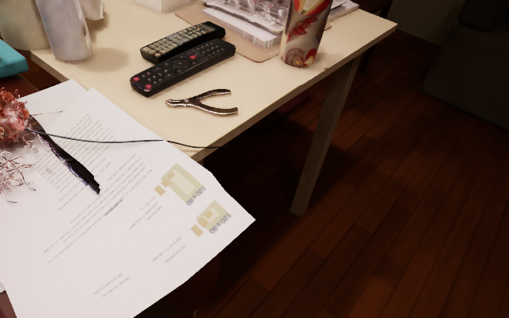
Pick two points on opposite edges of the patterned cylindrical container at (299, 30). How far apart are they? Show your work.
True size ≈ 6.9 cm
Edges: (284, 27), (322, 35)
Size in the image = √((322 - 284)² + (35 - 27)²) = 39 px
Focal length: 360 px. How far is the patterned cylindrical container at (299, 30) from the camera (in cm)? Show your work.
Depth = focal length · true size / size in the image = 360 · 6.9 / 39 = 63.7 cm
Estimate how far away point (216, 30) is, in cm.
67.5
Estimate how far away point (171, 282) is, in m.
0.318
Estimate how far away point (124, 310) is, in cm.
29.2
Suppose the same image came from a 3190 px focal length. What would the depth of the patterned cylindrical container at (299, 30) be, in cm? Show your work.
Depth = focal length · true size / size in the image = 3190 · 6.9 / 39 = 564.4 cm
